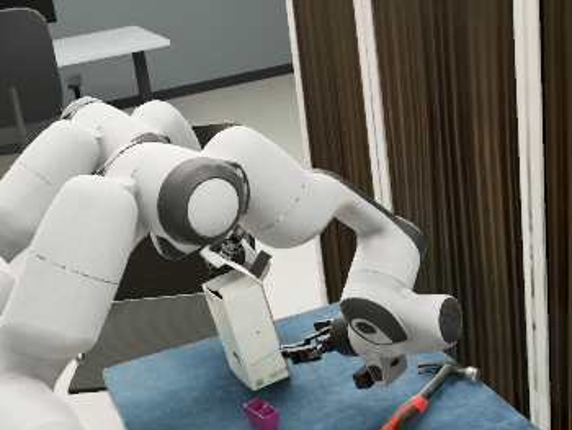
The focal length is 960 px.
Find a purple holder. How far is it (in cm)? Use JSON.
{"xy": [259, 409], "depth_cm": 163.4}
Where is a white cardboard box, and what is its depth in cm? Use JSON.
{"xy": [232, 293], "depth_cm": 169.1}
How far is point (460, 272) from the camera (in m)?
1.892
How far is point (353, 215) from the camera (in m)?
1.367
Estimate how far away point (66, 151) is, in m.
1.530
